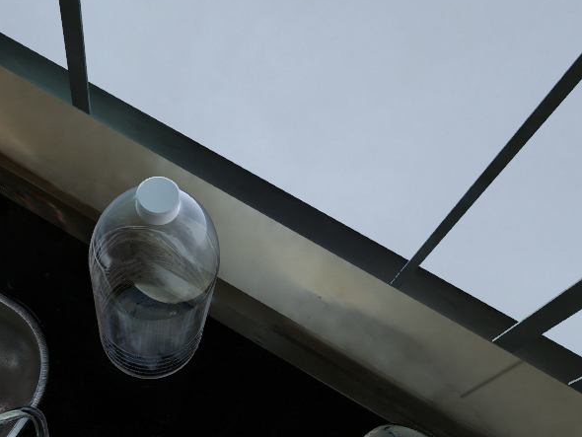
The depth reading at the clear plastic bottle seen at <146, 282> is 53 cm.
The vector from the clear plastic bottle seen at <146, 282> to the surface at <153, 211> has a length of 7 cm.
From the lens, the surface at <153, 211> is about 49 cm away.
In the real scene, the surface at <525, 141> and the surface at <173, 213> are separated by 24 cm, point to point.
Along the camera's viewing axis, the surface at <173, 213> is 50 cm out.
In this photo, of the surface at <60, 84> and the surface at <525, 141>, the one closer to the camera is the surface at <525, 141>.
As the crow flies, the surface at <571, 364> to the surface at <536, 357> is 3 cm.
